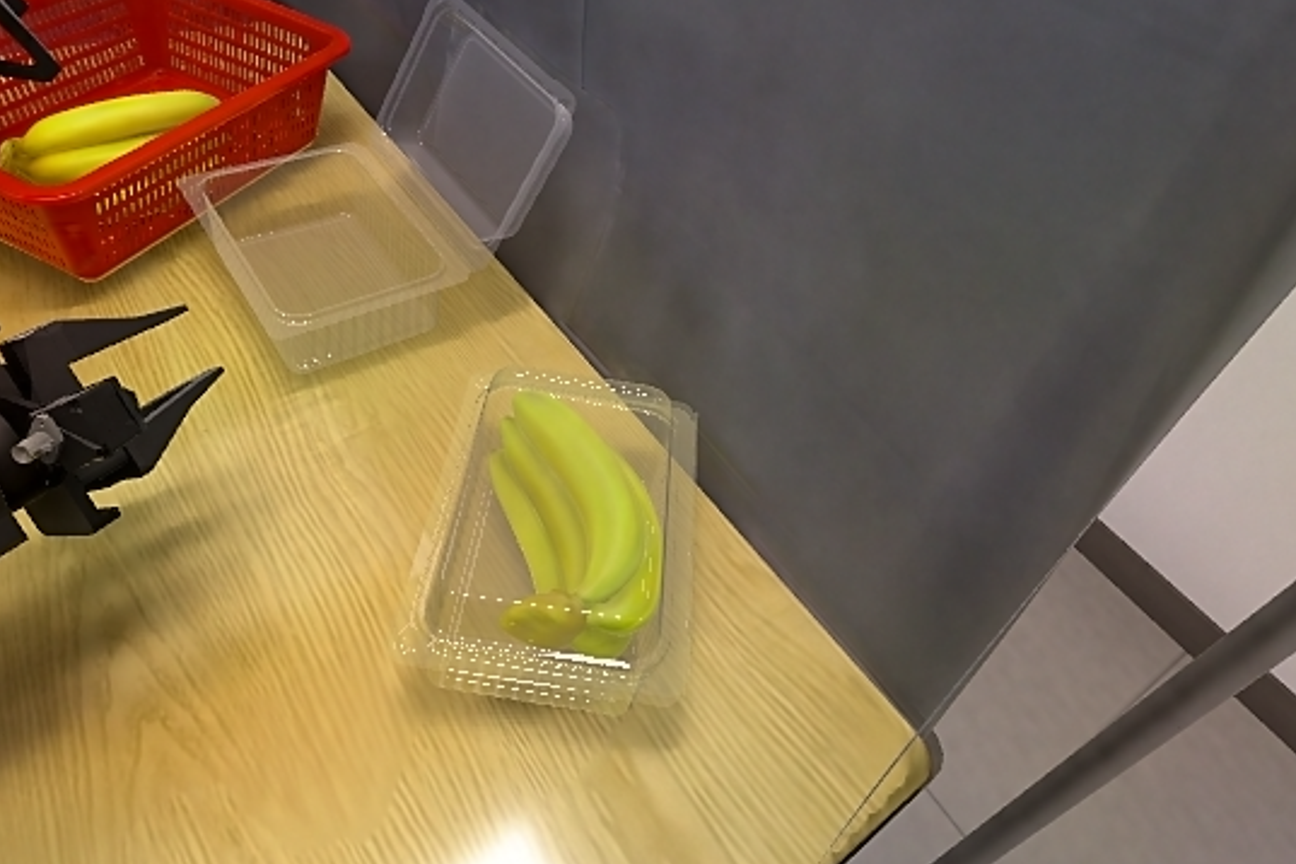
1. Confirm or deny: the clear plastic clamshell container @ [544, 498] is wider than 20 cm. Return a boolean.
false
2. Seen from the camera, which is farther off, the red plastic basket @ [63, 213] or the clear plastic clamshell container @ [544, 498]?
the red plastic basket
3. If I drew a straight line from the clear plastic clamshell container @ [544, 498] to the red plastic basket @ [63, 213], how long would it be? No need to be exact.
Looks like 41 cm.
